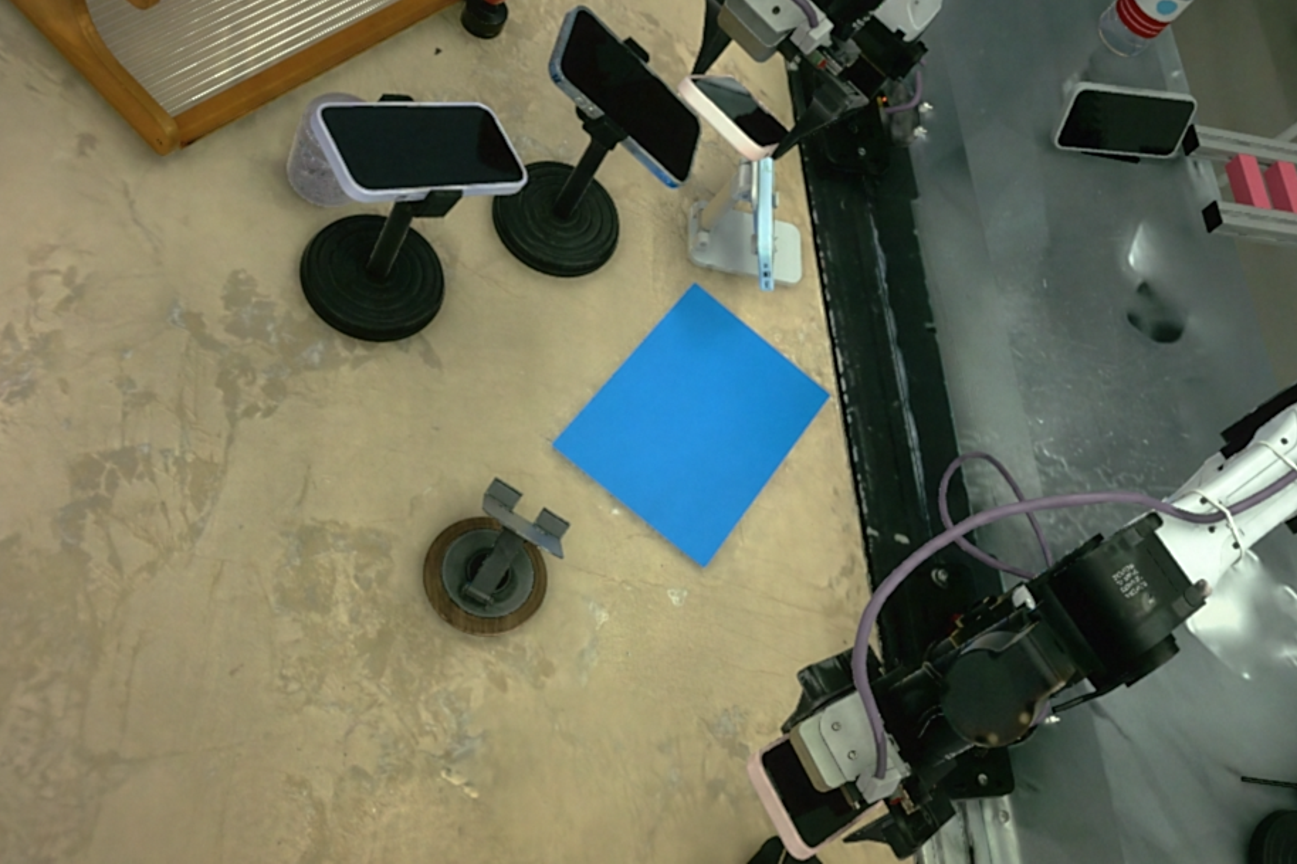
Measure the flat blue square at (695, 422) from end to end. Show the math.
Actual size ≈ 16.1 cm
Edge pixels: (622, 363), (767, 481)
Size in the image = √((767 − 622)² + (481 − 363)²) = 187 px
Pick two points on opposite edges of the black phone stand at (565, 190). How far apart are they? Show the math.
Actual size ≈ 10.0 cm
Edge pixels: (533, 161), (618, 238)
Size in the image = √((618 − 533)² + (238 − 161)²) = 115 px
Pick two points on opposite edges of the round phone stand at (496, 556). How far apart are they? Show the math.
Actual size ≈ 10.0 cm
Edge pixels: (453, 626), (522, 517)
Size in the image = √((522 − 453)² + (626 − 517)²) = 129 px
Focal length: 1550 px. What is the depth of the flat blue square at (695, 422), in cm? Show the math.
Depth = focal length × actual size ÷ size in the image = 1550 × 16.1 ÷ 187 = 133.4 cm
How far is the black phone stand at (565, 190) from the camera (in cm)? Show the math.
Depth = focal length × actual size ÷ size in the image = 1550 × 10.0 ÷ 115 = 134.8 cm
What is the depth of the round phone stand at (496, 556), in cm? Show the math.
Depth = focal length × actual size ÷ size in the image = 1550 × 10.0 ÷ 129 = 120.2 cm
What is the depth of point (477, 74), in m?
1.40
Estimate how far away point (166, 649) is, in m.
1.05
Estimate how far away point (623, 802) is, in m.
1.15
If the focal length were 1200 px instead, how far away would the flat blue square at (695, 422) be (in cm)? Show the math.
Depth = focal length × actual size ÷ size in the image = 1200 × 16.1 ÷ 187 = 103.3 cm
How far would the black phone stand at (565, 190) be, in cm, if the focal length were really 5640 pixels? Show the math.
Depth = focal length × actual size ÷ size in the image = 5640 × 10.0 ÷ 115 = 490.4 cm
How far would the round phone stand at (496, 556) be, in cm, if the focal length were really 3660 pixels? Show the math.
Depth = focal length × actual size ÷ size in the image = 3660 × 10.0 ÷ 129 = 283.7 cm
